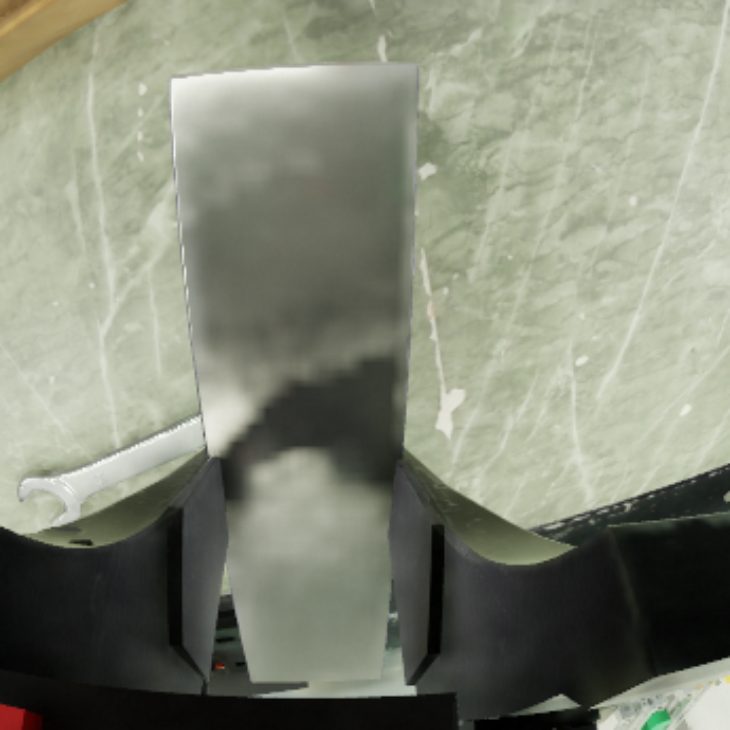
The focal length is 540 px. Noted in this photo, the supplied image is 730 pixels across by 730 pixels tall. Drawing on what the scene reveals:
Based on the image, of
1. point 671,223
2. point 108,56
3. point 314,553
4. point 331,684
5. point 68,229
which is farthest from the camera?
point 331,684

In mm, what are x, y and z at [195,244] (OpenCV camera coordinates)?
(-34, -25, 104)

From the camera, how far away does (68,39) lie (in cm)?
17.8

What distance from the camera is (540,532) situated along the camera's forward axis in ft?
1.203

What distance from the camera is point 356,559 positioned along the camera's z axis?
14.4cm

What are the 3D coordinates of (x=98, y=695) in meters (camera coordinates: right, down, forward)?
(-0.017, 0.022, 0.028)

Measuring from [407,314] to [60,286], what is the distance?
198mm

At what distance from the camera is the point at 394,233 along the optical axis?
108 mm

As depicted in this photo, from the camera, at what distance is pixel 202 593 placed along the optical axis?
103mm

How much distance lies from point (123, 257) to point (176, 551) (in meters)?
0.184

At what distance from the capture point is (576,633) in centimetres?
4.0

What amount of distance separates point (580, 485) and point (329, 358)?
0.965 ft

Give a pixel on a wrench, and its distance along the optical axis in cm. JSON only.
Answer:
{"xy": [153, 447], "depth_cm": 28.0}

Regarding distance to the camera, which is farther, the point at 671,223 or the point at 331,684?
the point at 331,684

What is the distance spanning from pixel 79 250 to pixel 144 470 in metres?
0.130

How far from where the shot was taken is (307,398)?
122 millimetres

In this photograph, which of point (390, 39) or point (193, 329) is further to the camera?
point (390, 39)

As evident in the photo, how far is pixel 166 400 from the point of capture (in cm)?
27.4
